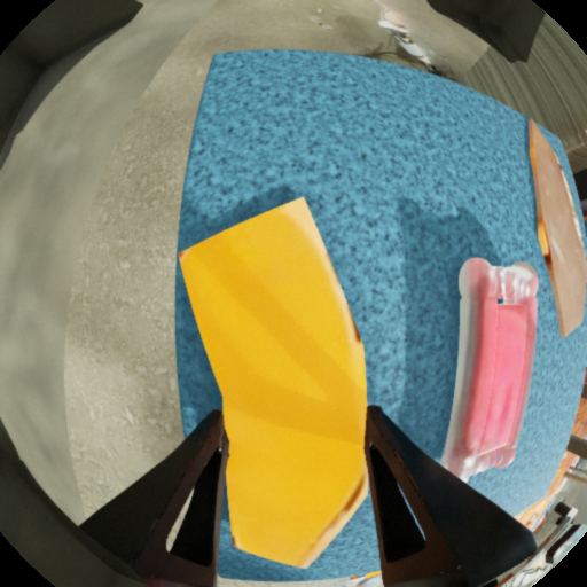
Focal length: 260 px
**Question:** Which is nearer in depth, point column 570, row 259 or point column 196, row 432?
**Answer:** Point column 196, row 432.

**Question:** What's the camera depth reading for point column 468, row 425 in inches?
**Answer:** 3.4 inches.

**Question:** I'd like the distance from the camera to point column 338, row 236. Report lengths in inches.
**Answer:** 4.1 inches.

